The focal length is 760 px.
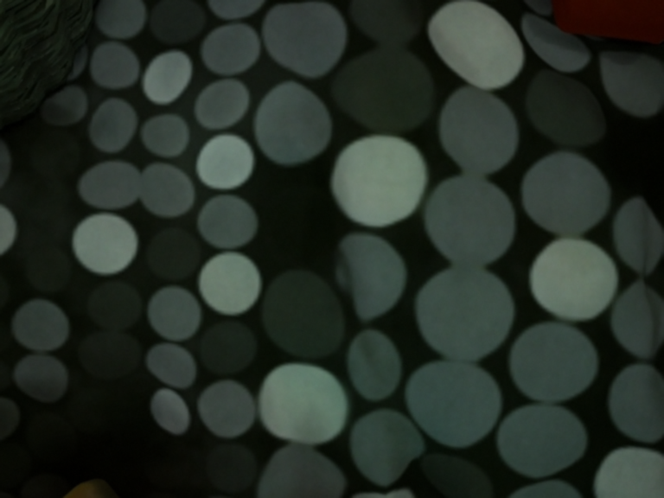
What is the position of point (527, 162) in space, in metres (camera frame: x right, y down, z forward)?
(0.095, -0.042, 0.370)

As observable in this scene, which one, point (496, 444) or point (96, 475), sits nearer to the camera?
point (496, 444)

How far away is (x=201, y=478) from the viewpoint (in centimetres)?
37.9

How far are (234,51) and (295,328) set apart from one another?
0.451ft

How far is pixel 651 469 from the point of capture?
0.374m

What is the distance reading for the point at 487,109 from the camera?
371 millimetres

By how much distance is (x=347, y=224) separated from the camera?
36.2 centimetres

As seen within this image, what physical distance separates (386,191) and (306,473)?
0.147 metres

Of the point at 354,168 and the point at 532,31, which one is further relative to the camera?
the point at 532,31

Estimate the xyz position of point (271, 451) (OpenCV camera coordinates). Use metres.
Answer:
(-0.030, 0.101, 0.380)

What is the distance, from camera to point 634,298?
36.3 centimetres

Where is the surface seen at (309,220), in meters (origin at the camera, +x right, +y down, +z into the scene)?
(-0.011, -0.014, 0.366)

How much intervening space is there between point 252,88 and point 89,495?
7.85 inches

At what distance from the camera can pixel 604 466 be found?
1.222ft

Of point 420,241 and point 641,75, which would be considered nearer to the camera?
point 420,241

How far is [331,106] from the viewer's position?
36.8 cm

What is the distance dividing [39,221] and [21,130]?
0.164 ft

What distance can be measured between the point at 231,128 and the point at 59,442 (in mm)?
179

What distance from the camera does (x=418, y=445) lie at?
0.375 metres

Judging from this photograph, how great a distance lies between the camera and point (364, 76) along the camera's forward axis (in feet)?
1.189

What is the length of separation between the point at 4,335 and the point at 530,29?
0.989 feet
